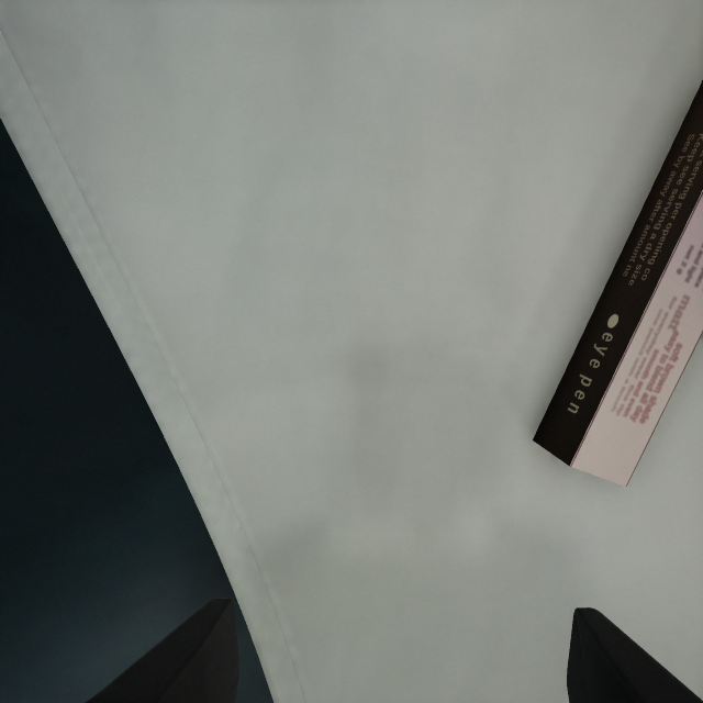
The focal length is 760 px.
<question>what depth is the point at (46, 372) at
Use centimeters.</question>
<answer>91.1</answer>
<question>How far does the point at (48, 510) lie from the point of view of this shot (centimeters)?</question>
<answer>95.2</answer>
<question>Estimate the distance that separates the point at (35, 661) and the point at (48, 510). Use centimeters.</question>
<answer>21.5</answer>
<question>Depth reading at the point at (88, 441) (centimeters)?</question>
<answer>94.5</answer>
<question>Which lies at the greater depth: the point at (200, 532) or the point at (23, 246)?</question>
<answer>point at (200, 532)</answer>
<question>Where along the depth axis is the point at (35, 661), counting from the camera (centimeters)?</question>
<answer>99.7</answer>
<question>Estimate the distance from the camera to the point at (19, 356). Use centimeters.</question>
<answer>89.7</answer>
